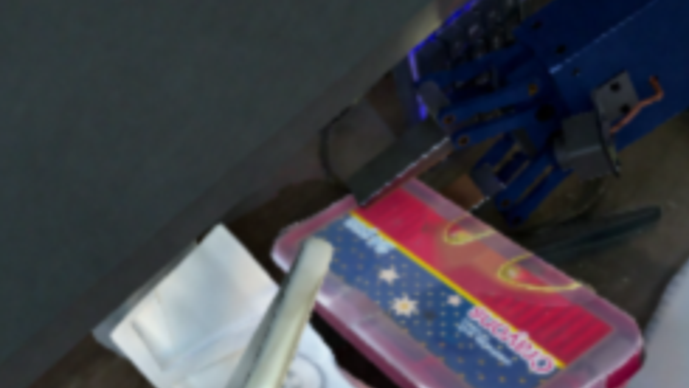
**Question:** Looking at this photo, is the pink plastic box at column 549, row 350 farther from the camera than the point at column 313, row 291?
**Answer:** Yep

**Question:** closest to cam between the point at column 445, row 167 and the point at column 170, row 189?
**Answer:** point at column 170, row 189

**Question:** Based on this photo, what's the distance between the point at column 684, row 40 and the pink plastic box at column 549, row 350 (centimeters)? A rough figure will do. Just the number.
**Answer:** 17

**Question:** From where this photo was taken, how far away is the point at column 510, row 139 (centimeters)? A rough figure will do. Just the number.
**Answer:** 50

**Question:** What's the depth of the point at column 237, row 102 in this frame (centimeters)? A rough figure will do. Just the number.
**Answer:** 32

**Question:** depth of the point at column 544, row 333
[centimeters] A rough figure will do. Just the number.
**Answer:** 40

